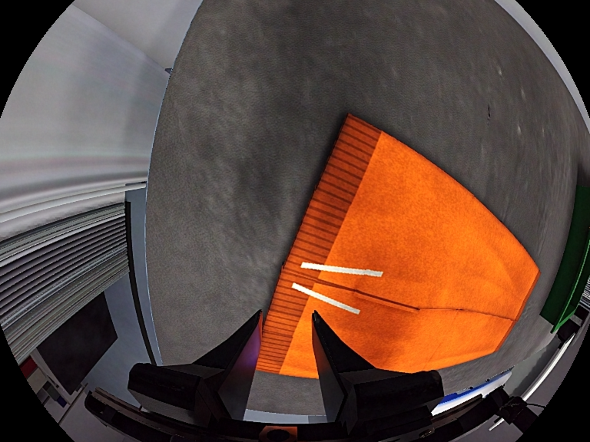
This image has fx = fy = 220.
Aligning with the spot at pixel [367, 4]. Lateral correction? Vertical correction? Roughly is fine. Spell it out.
three inches right; eleven inches up
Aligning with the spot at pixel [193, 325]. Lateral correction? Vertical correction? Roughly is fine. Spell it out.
four inches left; three inches down
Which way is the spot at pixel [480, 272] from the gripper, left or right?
right
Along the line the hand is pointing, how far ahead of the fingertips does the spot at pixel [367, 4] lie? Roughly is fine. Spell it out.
three inches
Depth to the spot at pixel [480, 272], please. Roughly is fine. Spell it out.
eight inches
